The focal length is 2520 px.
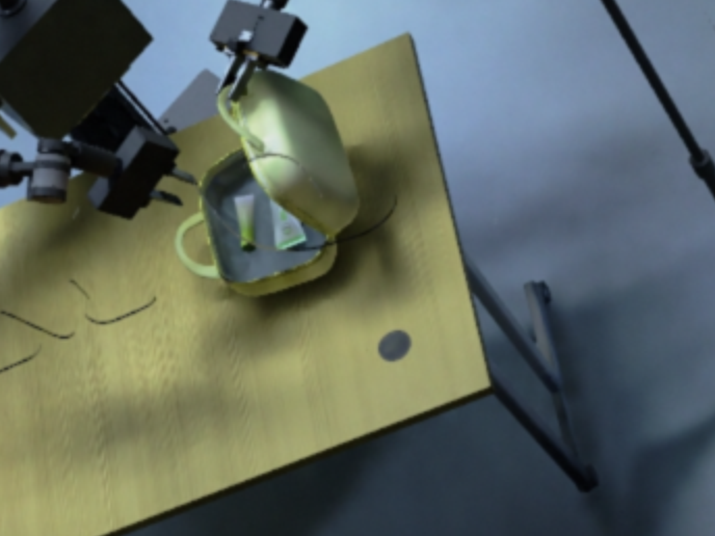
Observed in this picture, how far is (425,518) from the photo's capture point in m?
5.082

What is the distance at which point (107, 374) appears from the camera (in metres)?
4.619

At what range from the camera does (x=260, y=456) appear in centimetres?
438.4

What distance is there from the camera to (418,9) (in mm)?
5768

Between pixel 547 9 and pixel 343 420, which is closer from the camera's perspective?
pixel 343 420

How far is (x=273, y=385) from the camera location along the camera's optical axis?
175.17 inches

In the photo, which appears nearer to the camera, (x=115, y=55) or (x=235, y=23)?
(x=235, y=23)

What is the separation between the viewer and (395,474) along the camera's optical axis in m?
5.163

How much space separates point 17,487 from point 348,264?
0.727 metres

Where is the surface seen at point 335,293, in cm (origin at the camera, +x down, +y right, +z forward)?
(4.6, -3.9, 449.3)

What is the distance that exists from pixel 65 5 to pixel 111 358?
650 mm

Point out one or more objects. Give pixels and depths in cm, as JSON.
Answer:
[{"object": "pale yellow toiletry case", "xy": [279, 121], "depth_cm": 435.4}]

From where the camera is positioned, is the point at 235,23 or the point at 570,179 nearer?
the point at 235,23

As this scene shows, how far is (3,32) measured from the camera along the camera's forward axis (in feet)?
14.997

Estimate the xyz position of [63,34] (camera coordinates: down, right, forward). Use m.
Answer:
(-0.427, -0.537, 4.603)

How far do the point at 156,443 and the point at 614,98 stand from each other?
1.456 m

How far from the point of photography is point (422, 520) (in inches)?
200.07

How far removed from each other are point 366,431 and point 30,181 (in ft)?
2.337
